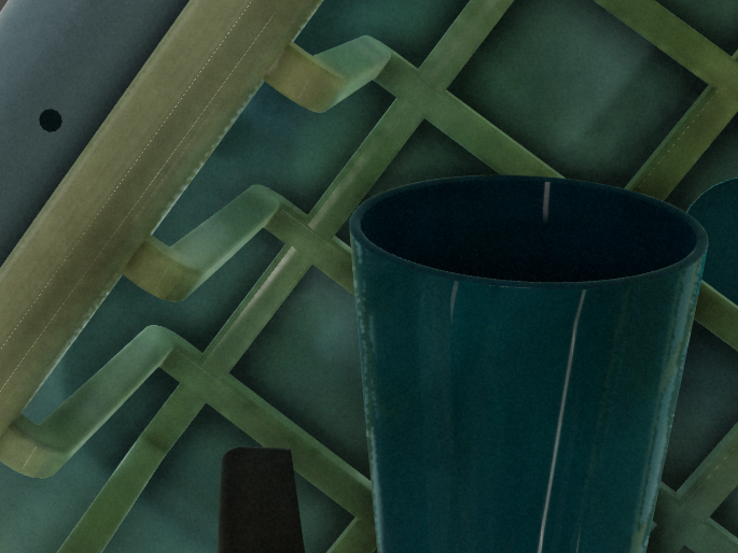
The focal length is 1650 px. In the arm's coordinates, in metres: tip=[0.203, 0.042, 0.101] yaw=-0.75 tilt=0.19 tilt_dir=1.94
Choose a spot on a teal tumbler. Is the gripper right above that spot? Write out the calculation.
Teal tumbler: pixel (534, 465)
Where the gripper would land: (514, 479)
Gap right in the picture ≈ 0.002 m
Gap up in the picture ≈ 0.002 m
Picture right, in the arm's axes = (cos(yaw), sin(yaw)) = (cos(-0.75), sin(-0.75)) = (0.732, -0.682)
Picture up, in the arm's axes = (-sin(yaw), cos(yaw)) = (0.682, 0.732)
Move = gap right × picture right + gap up × picture up = 0.002 × (0.732, -0.682) + 0.002 × (0.682, 0.732) = (0.003, 0.000) m
New position = tip + move = (0.203, 0.042) + (0.003, 0.000) = (0.206, 0.042) m
Distance to move = √(0.003² + 0.000²) = 0.003 m
Lined up (within 0.02 m)? 0.003 < 0.02, so yes
